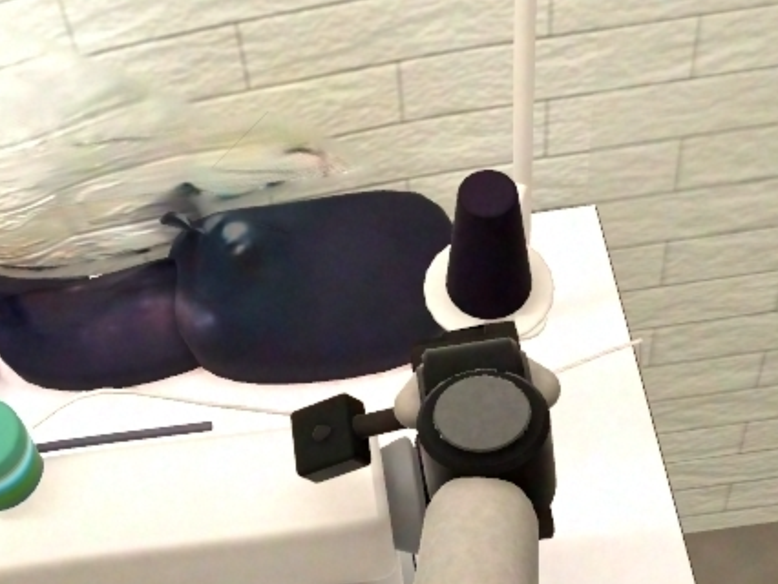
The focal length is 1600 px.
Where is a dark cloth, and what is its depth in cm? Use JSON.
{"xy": [313, 312], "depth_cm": 124.6}
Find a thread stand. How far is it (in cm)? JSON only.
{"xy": [543, 289], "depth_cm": 109.9}
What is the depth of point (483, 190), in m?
1.020
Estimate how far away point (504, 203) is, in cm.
101.2
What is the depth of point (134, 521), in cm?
101.1
